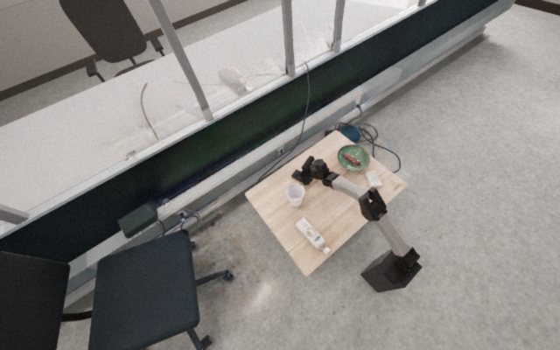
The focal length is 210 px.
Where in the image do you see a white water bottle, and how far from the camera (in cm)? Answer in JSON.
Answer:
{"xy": [308, 230], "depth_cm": 113.3}

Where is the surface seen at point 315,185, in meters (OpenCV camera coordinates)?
(0.220, 0.062, 1.332)

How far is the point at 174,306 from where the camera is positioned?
3.372 ft

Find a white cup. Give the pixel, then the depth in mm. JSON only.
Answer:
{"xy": [295, 189], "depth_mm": 1239}

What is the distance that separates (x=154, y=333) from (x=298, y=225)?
830 mm

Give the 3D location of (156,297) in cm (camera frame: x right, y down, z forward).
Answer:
(-60.8, 60.4, 105.5)

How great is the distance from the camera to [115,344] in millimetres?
971

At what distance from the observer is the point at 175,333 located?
38.73 inches

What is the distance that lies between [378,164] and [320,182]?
1.287ft

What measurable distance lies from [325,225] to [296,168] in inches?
16.35

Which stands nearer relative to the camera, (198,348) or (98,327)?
(98,327)

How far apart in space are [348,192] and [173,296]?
3.237 ft

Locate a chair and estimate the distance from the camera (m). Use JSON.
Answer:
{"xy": [139, 311], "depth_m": 1.030}

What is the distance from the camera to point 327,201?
126.7 centimetres

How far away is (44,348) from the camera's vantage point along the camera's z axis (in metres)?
0.852

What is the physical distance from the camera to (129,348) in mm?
961

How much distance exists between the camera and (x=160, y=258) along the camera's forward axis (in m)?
1.154

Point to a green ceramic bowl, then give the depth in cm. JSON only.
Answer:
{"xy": [357, 154], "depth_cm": 140.3}

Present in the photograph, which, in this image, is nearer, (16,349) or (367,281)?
(16,349)

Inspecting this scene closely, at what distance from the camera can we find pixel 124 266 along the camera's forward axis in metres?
1.150

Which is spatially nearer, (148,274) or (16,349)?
(16,349)
